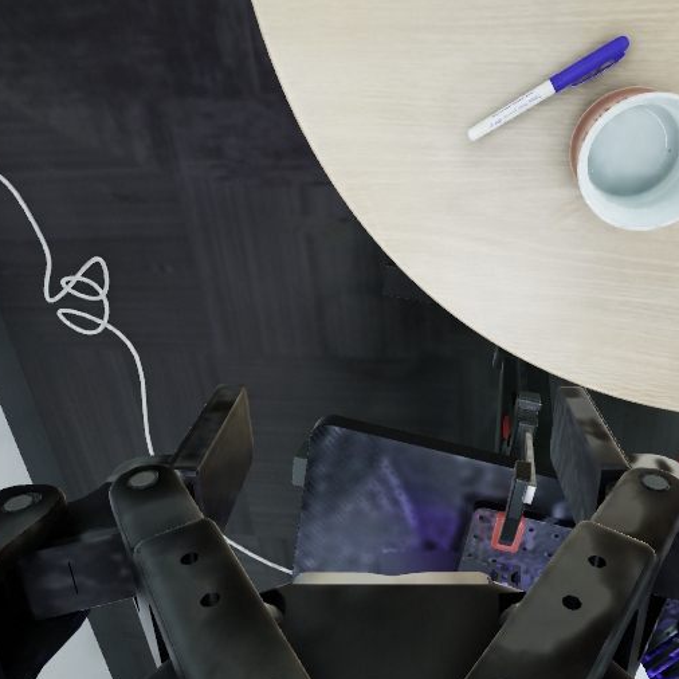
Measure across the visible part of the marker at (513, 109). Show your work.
Physical span: about 7.6 cm
Opposite edges: (468, 137), (552, 86)
Span in the image = sqrt((552 - 468)^2 + (137 - 86)^2) = 98 px
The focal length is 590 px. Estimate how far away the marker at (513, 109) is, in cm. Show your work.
Distance from the camera = focal length * physical span / span in the image = 590 * 7.6 / 98 = 45.8 cm
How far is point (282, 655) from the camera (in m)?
0.069
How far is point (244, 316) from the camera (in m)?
1.462
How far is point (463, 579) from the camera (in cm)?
9.0
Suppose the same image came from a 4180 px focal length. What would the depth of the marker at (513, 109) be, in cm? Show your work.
Distance from the camera = focal length * physical span / span in the image = 4180 * 7.6 / 98 = 324.2 cm
